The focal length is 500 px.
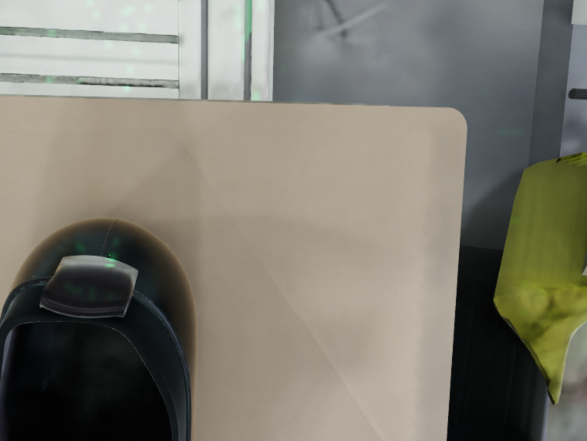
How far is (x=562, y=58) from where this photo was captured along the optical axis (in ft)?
4.295

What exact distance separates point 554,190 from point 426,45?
0.428m

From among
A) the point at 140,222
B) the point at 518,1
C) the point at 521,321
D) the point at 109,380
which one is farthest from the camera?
the point at 518,1

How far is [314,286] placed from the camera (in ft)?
0.825

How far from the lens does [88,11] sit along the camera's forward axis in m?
0.347

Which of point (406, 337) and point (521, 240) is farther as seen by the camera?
point (521, 240)

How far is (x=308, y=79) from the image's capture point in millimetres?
1163

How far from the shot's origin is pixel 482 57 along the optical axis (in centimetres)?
126.0

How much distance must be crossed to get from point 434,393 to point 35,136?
23.7 cm

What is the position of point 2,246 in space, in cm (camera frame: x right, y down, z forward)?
(-13.3, 1.2, 21.5)

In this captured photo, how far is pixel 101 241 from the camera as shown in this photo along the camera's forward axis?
156 millimetres

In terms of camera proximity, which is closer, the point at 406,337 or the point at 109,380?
the point at 109,380

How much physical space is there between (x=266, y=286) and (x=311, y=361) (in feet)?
0.149

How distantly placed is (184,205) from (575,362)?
0.681m

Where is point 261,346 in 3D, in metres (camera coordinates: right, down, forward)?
(-0.016, 0.063, 0.246)

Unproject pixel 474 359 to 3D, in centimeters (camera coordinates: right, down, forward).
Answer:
(23.0, 18.0, 65.3)

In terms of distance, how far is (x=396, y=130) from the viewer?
25.9cm

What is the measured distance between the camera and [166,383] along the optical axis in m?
0.145

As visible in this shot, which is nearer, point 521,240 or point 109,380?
point 109,380

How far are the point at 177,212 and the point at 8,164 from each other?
78mm

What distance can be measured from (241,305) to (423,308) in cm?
9.6

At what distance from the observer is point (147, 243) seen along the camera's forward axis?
6.65 inches

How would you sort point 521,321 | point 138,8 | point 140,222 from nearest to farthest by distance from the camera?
point 140,222 < point 138,8 < point 521,321
